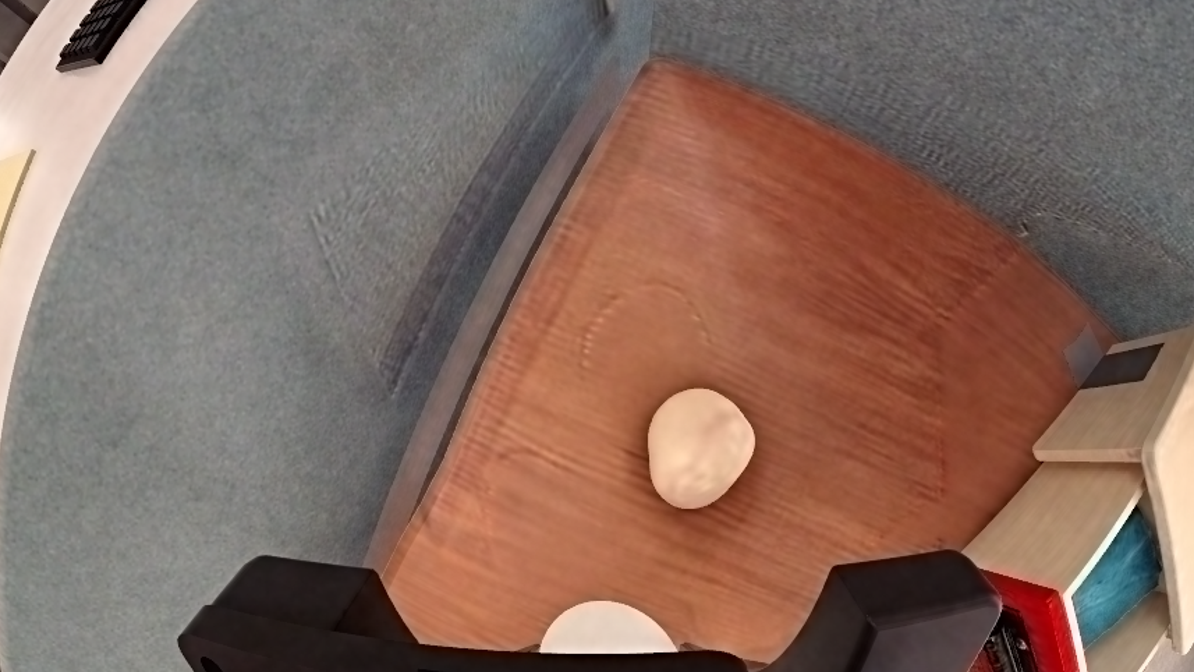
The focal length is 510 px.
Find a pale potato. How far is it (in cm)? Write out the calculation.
Position in the image: (712, 442)
Edge pixels: (655, 487), (736, 405)
Apparent size = sqrt((736 - 655)^2 + (487 - 405)^2) = 115 px
Actual size ≈ 4.7 cm
Distance = focal length * actual size / apparent size = 510 * 4.7 / 115 = 20.8 cm
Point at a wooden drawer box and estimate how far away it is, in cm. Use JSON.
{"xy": [1176, 386], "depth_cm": 13.8}
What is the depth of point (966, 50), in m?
0.15
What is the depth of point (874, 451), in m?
0.23
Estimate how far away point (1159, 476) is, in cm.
13.0
